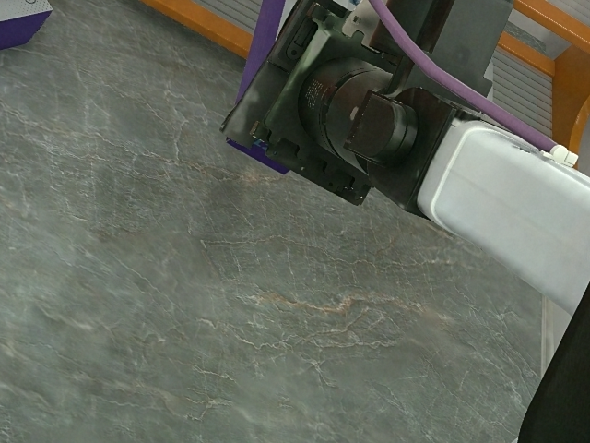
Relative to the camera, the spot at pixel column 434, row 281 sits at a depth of 1.34 meters.
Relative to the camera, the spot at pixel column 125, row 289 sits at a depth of 1.16 meters.
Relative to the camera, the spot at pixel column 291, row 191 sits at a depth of 1.30 meters.
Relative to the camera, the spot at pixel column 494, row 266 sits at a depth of 1.39 meters.
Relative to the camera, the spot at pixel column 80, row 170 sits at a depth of 1.20 meters.
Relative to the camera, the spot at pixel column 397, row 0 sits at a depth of 0.98 meters.
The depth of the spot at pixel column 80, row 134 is 1.21 meters.
